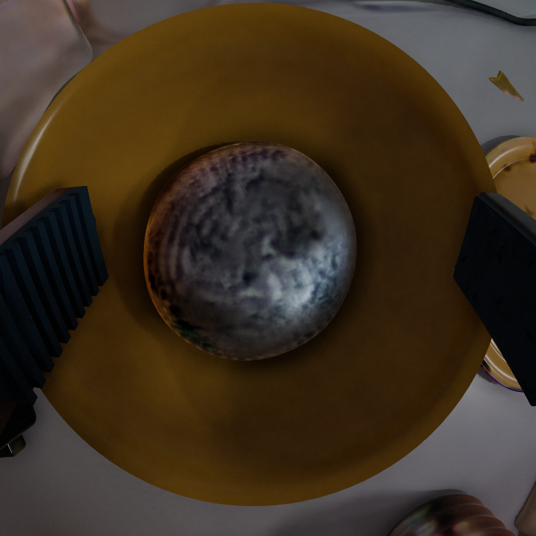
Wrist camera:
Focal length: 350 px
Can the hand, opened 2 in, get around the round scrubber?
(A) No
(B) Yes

(A) No

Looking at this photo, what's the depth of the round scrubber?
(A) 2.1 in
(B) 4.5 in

(B) 4.5 in

